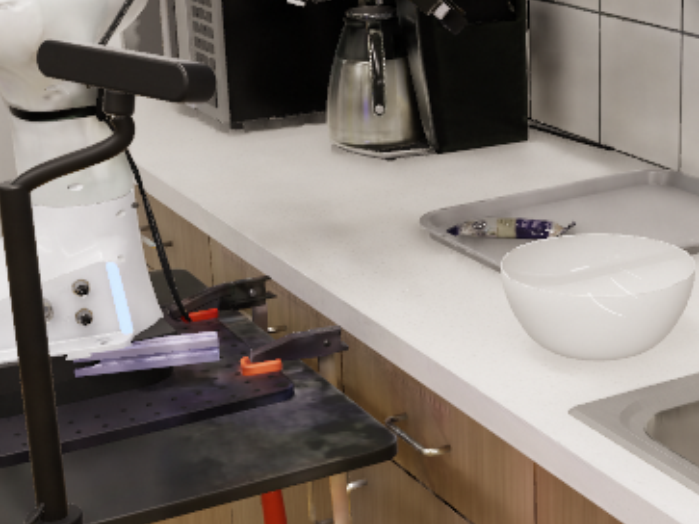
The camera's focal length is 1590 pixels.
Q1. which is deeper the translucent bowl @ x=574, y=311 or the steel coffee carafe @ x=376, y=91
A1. The steel coffee carafe.

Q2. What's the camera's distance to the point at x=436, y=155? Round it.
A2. 2.4 metres.

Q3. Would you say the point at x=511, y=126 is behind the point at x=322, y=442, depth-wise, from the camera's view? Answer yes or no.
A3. Yes.

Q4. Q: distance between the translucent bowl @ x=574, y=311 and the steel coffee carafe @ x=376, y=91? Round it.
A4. 0.9 metres.

